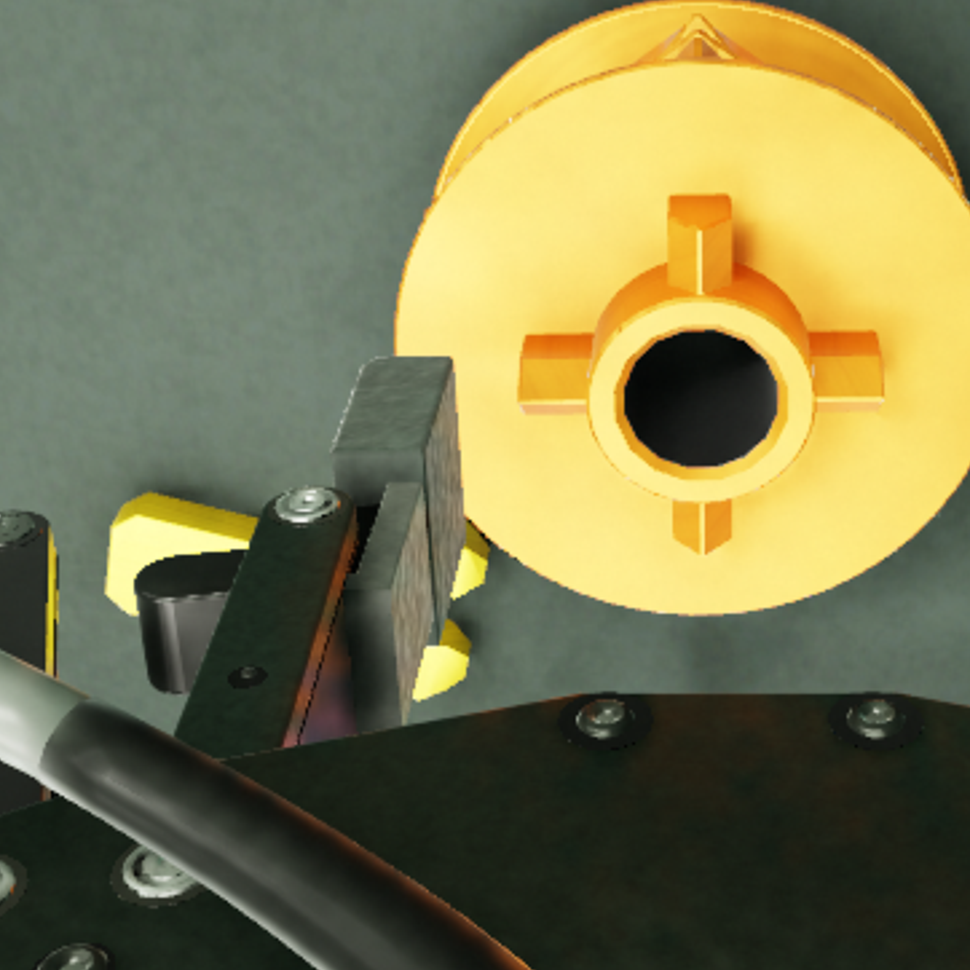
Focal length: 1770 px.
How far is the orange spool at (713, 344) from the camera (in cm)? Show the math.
Actual size ≈ 6.5 cm
Edge pixels: (573, 27), (822, 591)
Size in the image = √((822 - 573)² + (591 - 27)²) = 617 px
Distance from the camera = focal length · actual size / size in the image = 1770 · 6.5 / 617 = 18.6 cm
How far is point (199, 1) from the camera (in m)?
0.197
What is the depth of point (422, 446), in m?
0.139
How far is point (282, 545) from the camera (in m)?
0.126
